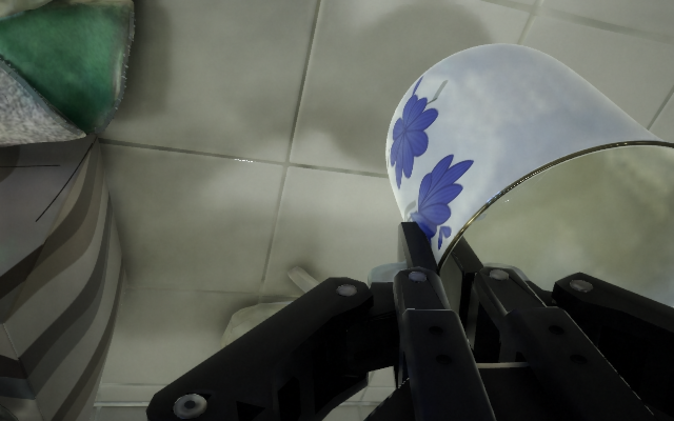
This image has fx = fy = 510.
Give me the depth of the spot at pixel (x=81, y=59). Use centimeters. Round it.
24
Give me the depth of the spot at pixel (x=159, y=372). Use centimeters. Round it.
40
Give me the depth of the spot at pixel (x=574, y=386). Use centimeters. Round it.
8
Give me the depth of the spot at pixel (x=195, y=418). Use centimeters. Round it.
8
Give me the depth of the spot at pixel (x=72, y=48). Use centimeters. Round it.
23
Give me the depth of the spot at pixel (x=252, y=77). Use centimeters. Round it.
26
